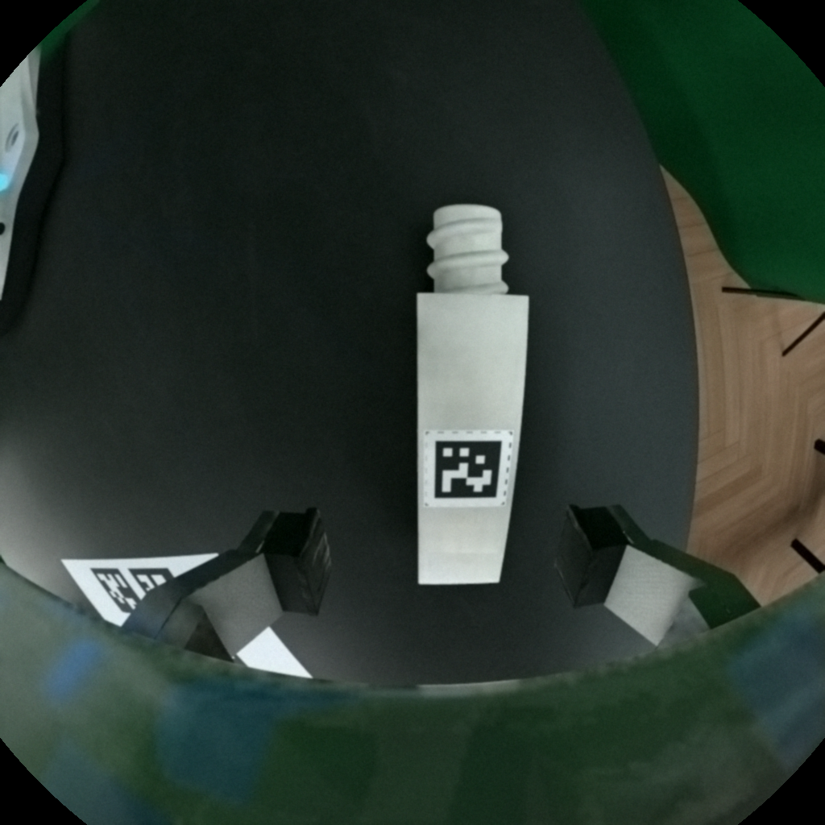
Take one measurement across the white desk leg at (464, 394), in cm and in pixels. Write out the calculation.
Physical span ≈ 3.0 cm
Opposite edges: (418, 394), (523, 394)
Span in pixels = 523 - 418 = 105 px
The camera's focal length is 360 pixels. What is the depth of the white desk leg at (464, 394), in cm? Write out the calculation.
Depth = focal length × physical span / span in pixels = 360 × 3.0 / 105 = 10.3 cm
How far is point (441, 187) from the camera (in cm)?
10.7
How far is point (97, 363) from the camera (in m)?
0.132
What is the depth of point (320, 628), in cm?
17.8
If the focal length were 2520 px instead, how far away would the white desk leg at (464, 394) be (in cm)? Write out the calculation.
Depth = focal length × physical span / span in pixels = 2520 × 3.0 / 105 = 72.0 cm
